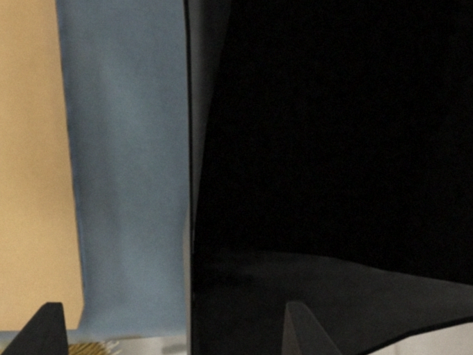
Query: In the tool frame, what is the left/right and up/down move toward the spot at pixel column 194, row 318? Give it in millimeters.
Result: Right by 4 millimeters, then down by 111 millimeters
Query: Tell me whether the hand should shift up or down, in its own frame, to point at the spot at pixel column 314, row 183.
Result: Down
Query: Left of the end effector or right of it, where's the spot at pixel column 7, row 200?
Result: Left
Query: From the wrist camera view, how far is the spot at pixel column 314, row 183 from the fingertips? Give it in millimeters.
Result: 364 millimeters
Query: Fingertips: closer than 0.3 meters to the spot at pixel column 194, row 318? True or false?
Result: True
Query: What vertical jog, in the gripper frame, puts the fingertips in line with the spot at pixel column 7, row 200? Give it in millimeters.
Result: Down by 215 millimeters
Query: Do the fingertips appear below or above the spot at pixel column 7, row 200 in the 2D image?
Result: Below
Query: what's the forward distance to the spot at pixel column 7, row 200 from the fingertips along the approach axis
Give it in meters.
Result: 0.307 meters
